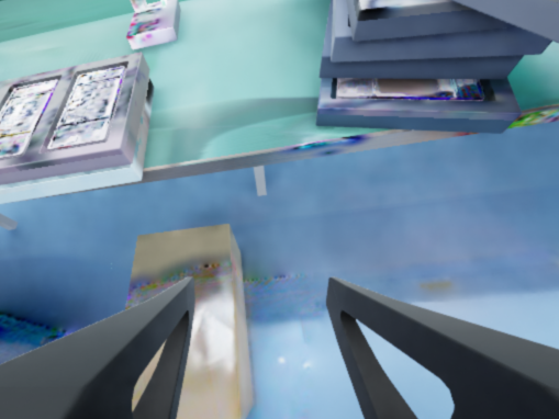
Find the depth of the dark rectangular holder at (377, 24).
267 mm
What's the depth to the tray at (407, 46)?
296 mm
Taking 170 mm as the threshold, is the point at (191, 116) beyond it from the camera?
Yes
Is the point at (253, 87) less than 650 mm out from the lens?
Yes
Depth reading at the point at (460, 35)?
287 mm
Could you estimate how far the point at (179, 248) is from the camera?
744 mm
